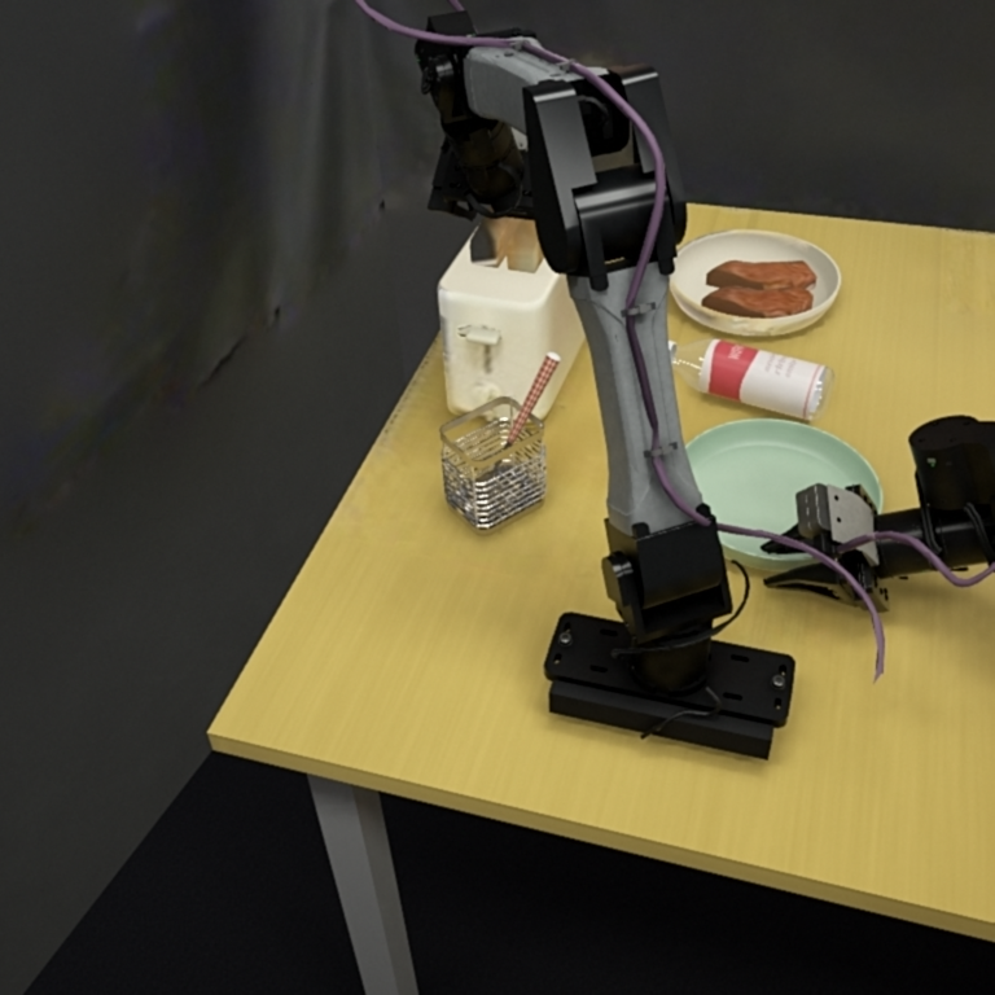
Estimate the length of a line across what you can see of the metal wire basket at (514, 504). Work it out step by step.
Actual size ~ 12.7 cm
Edges: (490, 401), (497, 530)
Size in pixels = sqrt((497 - 490)**2 + (530 - 401)**2) = 129 px
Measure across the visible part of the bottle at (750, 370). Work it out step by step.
Actual size ~ 5.8 cm
Edges: (743, 402), (756, 349)
Size in pixels = sqrt((756 - 743)**2 + (402 - 349)**2) = 55 px
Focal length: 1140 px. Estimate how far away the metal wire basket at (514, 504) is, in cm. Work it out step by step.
Depth = focal length * actual size / size in pixels = 1140 * 12.7 / 129 = 112.2 cm
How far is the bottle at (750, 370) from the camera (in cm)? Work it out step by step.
Depth = focal length * actual size / size in pixels = 1140 * 5.8 / 55 = 120.2 cm
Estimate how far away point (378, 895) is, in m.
1.203
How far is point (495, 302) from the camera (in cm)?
114.2
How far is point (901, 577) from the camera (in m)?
1.021
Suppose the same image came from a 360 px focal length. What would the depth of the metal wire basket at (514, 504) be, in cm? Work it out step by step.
Depth = focal length * actual size / size in pixels = 360 * 12.7 / 129 = 35.4 cm
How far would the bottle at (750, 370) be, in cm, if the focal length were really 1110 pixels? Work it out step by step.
Depth = focal length * actual size / size in pixels = 1110 * 5.8 / 55 = 117.1 cm
